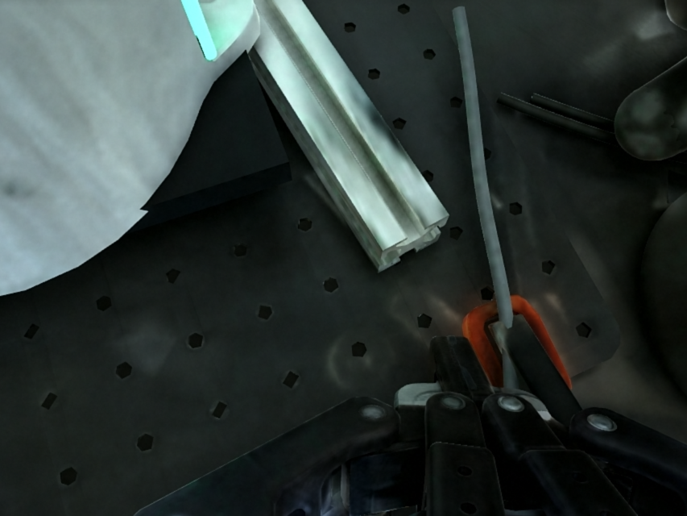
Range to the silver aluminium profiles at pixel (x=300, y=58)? 20.5 cm
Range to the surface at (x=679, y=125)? 19.7 cm
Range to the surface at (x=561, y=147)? 22.8 cm
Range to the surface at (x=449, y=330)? 19.1 cm
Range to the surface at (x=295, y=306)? 19.4 cm
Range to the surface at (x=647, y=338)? 20.3 cm
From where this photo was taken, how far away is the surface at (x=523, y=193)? 20.7 cm
